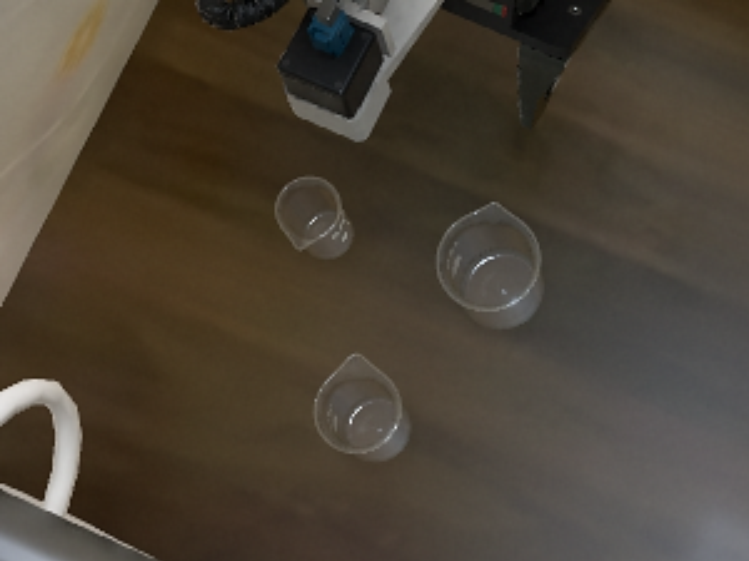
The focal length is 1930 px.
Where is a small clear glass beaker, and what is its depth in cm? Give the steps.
Pixel: (345, 402)
Edges: (334, 448), (392, 384)
Apparent size = sqrt((392 - 334)^2 + (448 - 384)^2) = 86 px
Actual size: about 4.8 cm
Depth = focal length * actual size / apparent size = 1930 * 4.8 / 86 = 107.7 cm
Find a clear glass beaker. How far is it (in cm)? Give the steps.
Pixel: (475, 253)
Edges: (458, 304), (531, 230)
Apparent size = sqrt((531 - 458)^2 + (304 - 230)^2) = 104 px
Actual size: about 5.9 cm
Depth = focal length * actual size / apparent size = 1930 * 5.9 / 104 = 109.5 cm
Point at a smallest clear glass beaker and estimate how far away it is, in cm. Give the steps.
Pixel: (310, 210)
Edges: (284, 233), (341, 205)
Apparent size = sqrt((341 - 284)^2 + (233 - 205)^2) = 64 px
Actual size: about 3.7 cm
Depth = focal length * actual size / apparent size = 1930 * 3.7 / 64 = 111.6 cm
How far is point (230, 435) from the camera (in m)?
1.15
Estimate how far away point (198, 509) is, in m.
1.14
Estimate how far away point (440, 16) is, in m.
1.20
